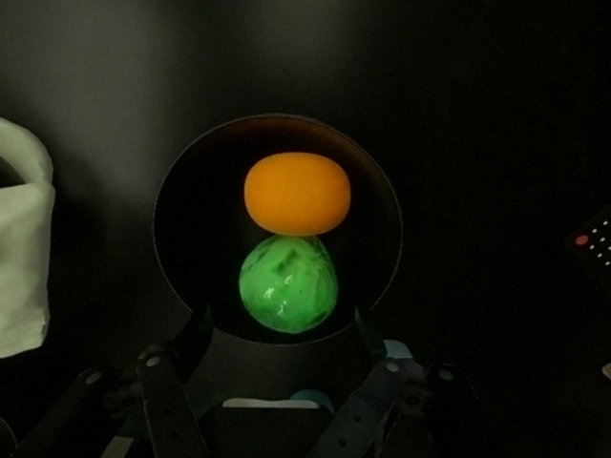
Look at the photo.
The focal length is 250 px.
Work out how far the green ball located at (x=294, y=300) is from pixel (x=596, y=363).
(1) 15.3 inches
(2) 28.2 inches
1
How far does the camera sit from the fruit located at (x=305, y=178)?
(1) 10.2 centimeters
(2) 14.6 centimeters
2
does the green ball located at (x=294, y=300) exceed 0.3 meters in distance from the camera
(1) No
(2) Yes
1
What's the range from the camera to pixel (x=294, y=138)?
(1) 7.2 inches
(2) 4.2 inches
1
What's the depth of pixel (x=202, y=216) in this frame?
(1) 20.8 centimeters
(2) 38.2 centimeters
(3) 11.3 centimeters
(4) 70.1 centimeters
1
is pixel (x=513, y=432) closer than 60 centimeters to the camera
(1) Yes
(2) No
1
